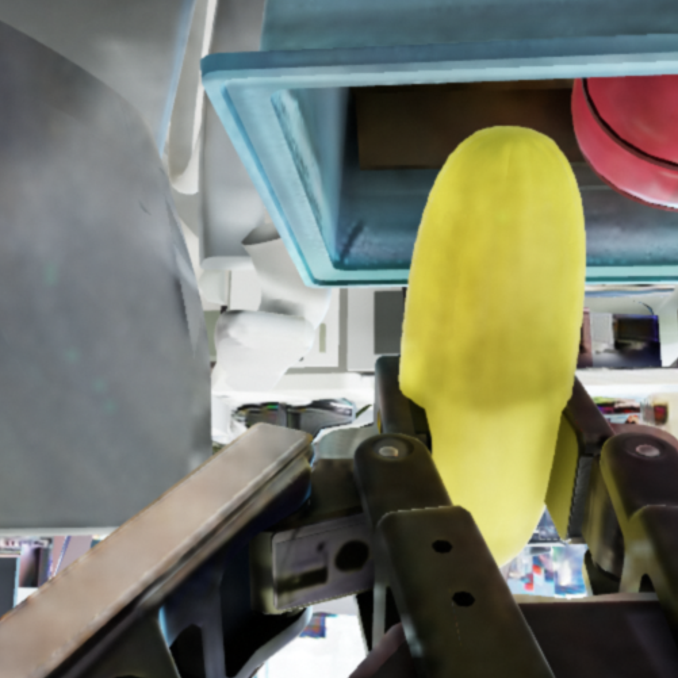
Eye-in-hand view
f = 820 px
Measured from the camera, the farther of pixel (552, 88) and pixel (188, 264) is pixel (188, 264).
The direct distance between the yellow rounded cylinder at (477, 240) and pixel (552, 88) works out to nine centimetres.
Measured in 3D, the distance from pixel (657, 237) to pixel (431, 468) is ten centimetres.
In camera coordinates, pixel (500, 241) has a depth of twelve centimetres.
